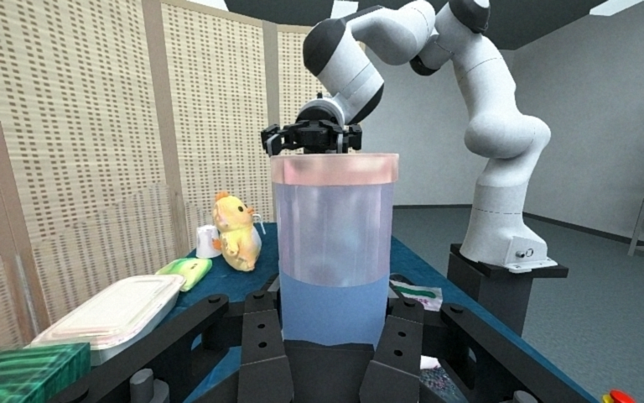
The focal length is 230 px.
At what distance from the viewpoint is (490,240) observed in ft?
1.965

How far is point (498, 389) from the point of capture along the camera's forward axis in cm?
7.0

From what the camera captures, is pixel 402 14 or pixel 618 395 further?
pixel 618 395

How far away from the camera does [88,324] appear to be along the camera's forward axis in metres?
0.326

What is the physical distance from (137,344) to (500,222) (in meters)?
0.726

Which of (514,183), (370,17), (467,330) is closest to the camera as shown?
(467,330)

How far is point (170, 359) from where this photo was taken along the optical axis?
0.074 metres

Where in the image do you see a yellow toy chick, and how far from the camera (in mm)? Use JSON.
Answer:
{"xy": [233, 246], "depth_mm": 551}

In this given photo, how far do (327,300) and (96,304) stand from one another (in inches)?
18.83

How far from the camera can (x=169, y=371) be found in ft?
0.243

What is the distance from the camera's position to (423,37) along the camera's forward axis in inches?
21.10

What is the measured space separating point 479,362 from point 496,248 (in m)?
0.651

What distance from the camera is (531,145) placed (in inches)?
21.92

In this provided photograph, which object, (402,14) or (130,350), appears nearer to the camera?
(130,350)

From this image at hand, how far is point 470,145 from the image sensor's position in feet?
1.850

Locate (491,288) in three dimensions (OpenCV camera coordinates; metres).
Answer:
(0.444, 0.227, 0.597)

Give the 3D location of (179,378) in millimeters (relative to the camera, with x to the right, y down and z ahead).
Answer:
(-49, 60, 78)

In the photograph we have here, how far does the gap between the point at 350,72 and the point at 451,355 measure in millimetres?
439
